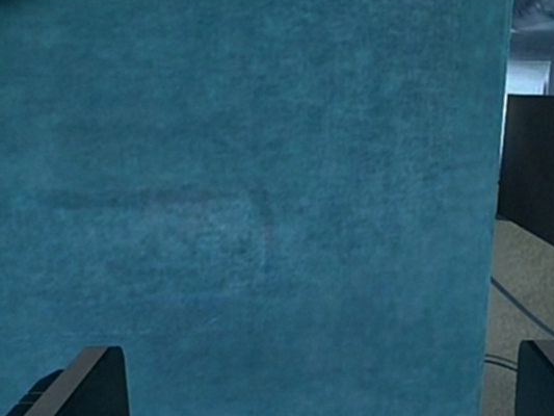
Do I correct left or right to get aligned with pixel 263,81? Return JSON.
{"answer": "left"}
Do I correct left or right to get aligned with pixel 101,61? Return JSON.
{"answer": "left"}
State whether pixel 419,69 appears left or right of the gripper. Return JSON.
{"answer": "right"}
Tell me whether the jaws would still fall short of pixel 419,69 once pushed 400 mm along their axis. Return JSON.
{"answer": false}
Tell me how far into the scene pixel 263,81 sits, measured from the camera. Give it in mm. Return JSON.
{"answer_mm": 411}
